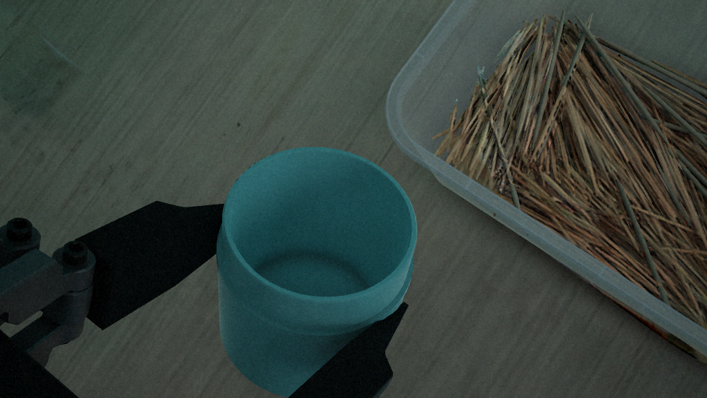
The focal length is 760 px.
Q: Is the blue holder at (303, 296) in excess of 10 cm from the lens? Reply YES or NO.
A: YES.
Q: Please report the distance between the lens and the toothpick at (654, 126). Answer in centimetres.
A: Approx. 30.3 cm.
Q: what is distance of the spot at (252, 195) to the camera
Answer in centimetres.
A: Approx. 20.7 cm.
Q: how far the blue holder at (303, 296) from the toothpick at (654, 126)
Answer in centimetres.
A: Approx. 18.9 cm.
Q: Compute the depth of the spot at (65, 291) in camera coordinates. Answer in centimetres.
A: Approx. 16.6 cm.
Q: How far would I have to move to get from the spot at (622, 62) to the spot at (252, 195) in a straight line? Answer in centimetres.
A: Approx. 18.1 cm.
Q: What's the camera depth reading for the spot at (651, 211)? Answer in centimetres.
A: Approx. 29.5 cm.
